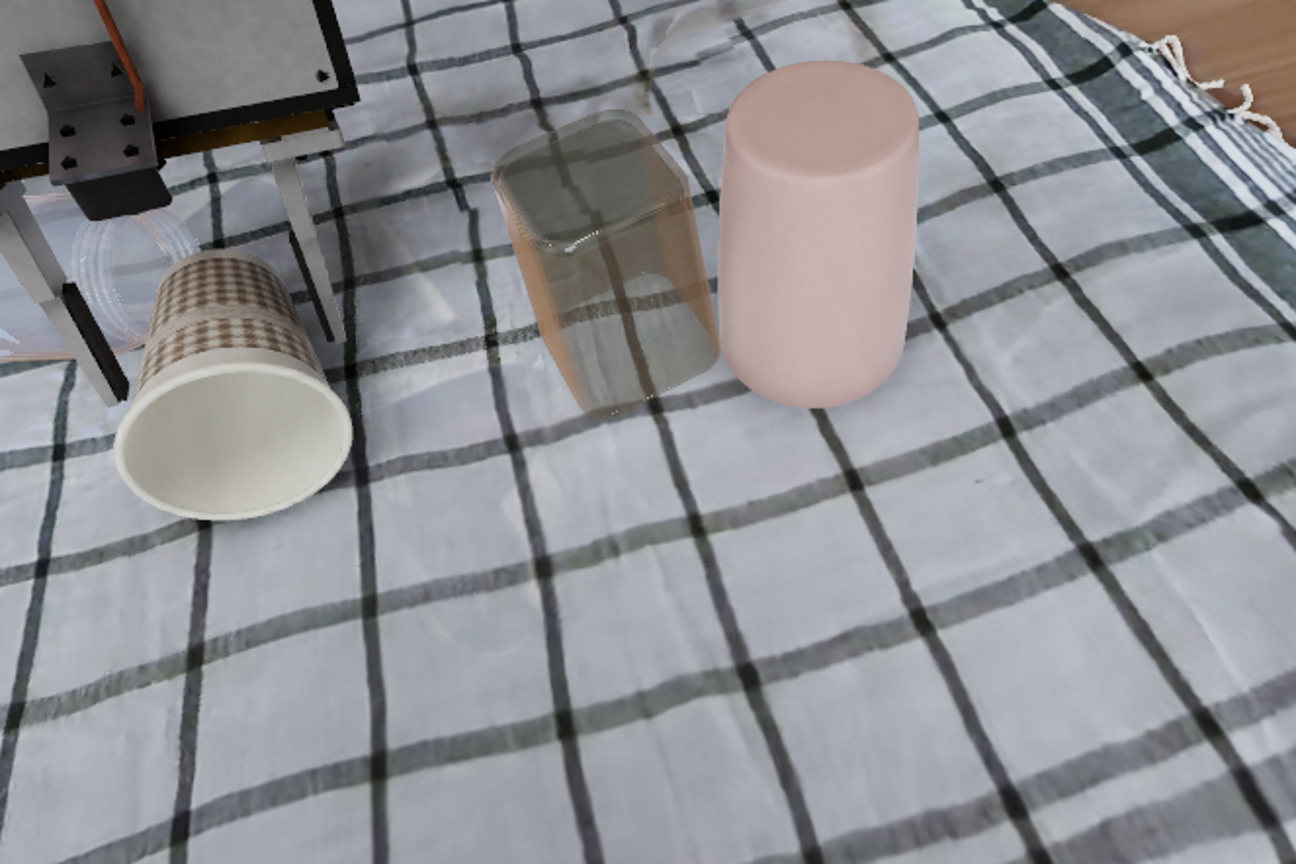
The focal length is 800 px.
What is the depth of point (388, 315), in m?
0.363
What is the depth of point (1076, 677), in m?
0.247
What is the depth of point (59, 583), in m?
0.302
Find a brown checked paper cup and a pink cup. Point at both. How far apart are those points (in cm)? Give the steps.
Brown checked paper cup: pixel (237, 401), depth: about 33.8 cm
Pink cup: pixel (837, 194), depth: about 23.1 cm
Offset in the image plane: about 24.0 cm
Depth offset = 33.8 - 23.1 = 10.7 cm
Distance = sqrt(offset in the image plane^2 + depth offset^2) = sqrt(24.0^2 + 10.7^2) = 26.3 cm
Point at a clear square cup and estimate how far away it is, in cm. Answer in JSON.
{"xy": [560, 198], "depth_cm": 25.8}
